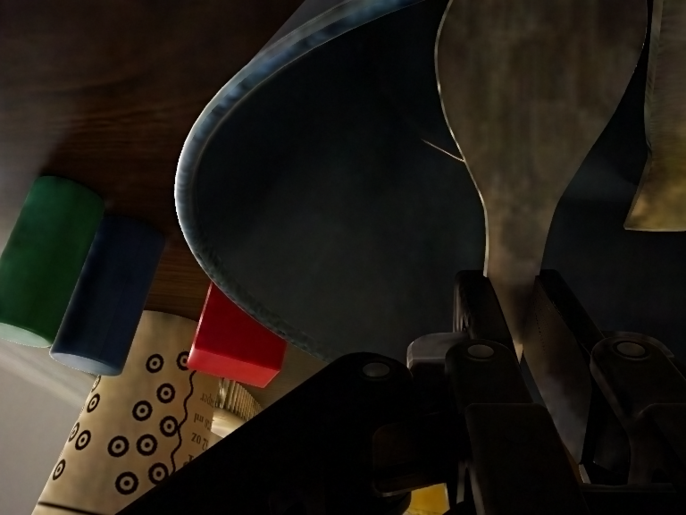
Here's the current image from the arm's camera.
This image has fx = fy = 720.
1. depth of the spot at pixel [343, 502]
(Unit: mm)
~120 mm
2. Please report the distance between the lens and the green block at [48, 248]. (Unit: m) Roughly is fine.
~0.26 m
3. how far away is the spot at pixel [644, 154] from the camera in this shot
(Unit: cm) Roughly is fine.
~19 cm
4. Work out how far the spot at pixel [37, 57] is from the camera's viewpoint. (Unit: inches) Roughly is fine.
~8 in
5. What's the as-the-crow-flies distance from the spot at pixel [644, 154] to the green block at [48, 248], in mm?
~201 mm
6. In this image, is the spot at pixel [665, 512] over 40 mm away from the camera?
Yes
